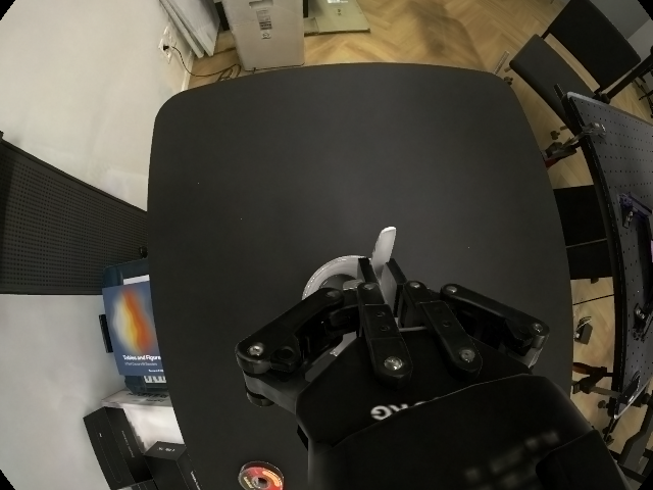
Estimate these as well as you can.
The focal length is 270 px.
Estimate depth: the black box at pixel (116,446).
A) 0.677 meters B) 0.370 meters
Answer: B) 0.370 meters
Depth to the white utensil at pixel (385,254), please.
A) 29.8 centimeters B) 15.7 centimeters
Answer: B) 15.7 centimeters
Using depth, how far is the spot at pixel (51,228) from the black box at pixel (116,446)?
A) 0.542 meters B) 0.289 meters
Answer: A) 0.542 meters
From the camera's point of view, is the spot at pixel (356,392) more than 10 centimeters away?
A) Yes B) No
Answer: B) No
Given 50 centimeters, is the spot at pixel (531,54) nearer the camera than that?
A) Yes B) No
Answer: B) No
